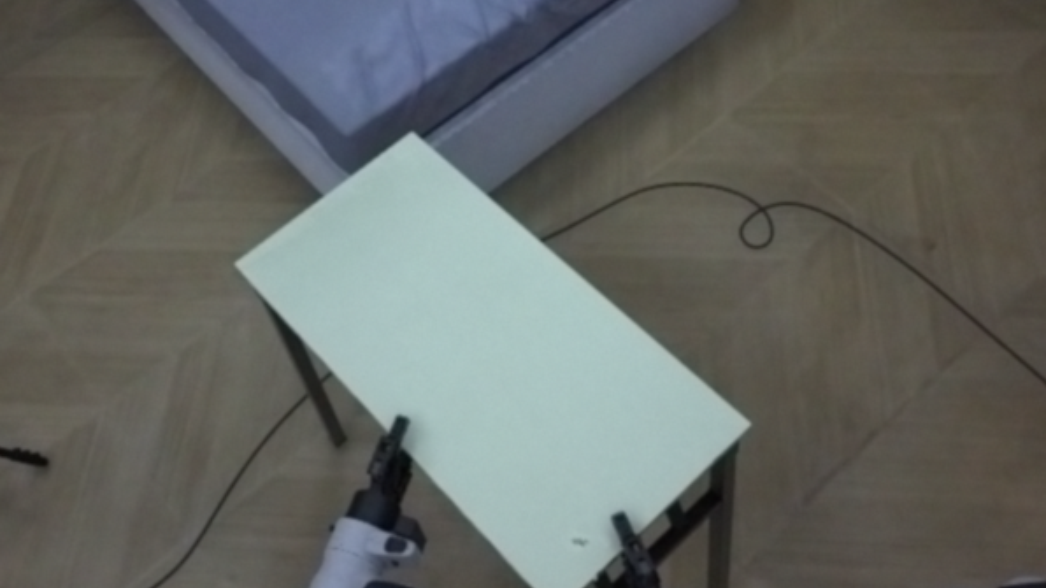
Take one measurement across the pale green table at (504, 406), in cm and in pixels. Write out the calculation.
Actual span ≈ 39.4 cm
Endpoints: (435, 482), (605, 298)
Span in pixels = sqrt((605 - 435)^2 + (482 - 298)^2) = 251 px
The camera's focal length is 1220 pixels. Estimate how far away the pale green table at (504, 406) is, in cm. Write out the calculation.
Distance from the camera = focal length * actual span / span in pixels = 1220 * 39.4 / 251 = 191.5 cm
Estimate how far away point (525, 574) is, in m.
1.687
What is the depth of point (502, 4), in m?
2.779
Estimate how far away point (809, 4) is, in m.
3.288
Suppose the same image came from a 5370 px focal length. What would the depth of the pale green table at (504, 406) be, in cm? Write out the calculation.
Distance from the camera = focal length * actual span / span in pixels = 5370 * 39.4 / 251 = 842.9 cm
